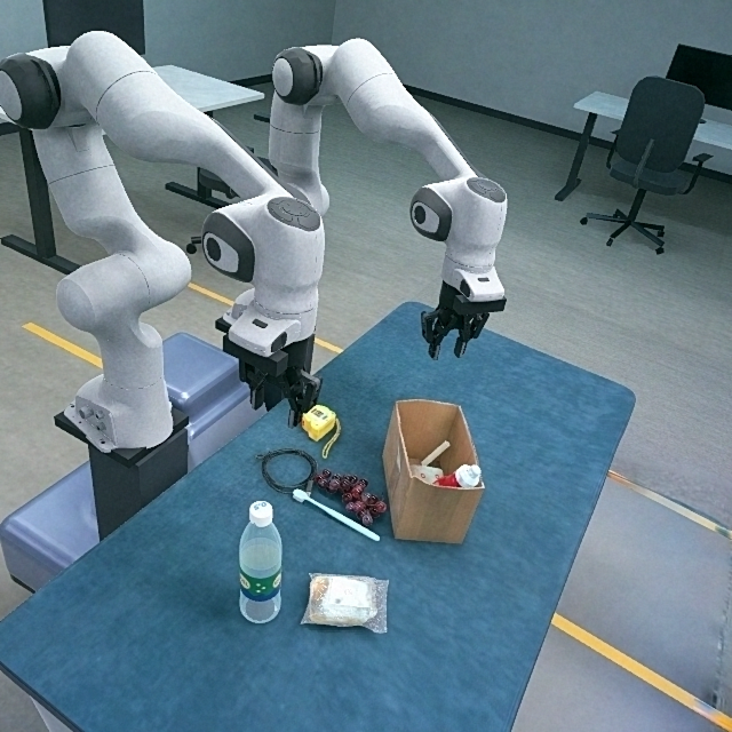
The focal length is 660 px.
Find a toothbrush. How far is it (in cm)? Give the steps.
Position in the image: (299, 495)
Edges: (292, 492), (379, 536)
Size in pixels = sqrt((379 - 292)^2 + (536 - 492)^2) = 97 px
Actual size ≈ 18.7 cm
Distance = focal length * actual size / size in pixels = 660 * 18.7 / 97 = 127.2 cm
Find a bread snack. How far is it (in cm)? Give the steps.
Position in the image: (325, 594)
Edges: (310, 597), (386, 606)
Size in pixels = sqrt((386 - 310)^2 + (606 - 597)^2) = 77 px
Actual size ≈ 12.7 cm
Distance = focal length * actual size / size in pixels = 660 * 12.7 / 77 = 108.9 cm
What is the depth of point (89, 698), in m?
0.923
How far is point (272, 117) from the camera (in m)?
1.403
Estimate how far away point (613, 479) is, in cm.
262.9
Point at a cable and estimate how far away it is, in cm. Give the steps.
Position in the image: (304, 455)
Edges: (261, 468), (316, 473)
Size in pixels = sqrt((316 - 261)^2 + (473 - 468)^2) = 55 px
Actual size ≈ 11.0 cm
Distance = focal length * actual size / size in pixels = 660 * 11.0 / 55 = 132.0 cm
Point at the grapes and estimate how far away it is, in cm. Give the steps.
Position in the image: (361, 501)
Edges: (324, 468), (379, 513)
Size in pixels = sqrt((379 - 324)^2 + (513 - 468)^2) = 71 px
Actual size ≈ 14.4 cm
Distance = focal length * actual size / size in pixels = 660 * 14.4 / 71 = 133.9 cm
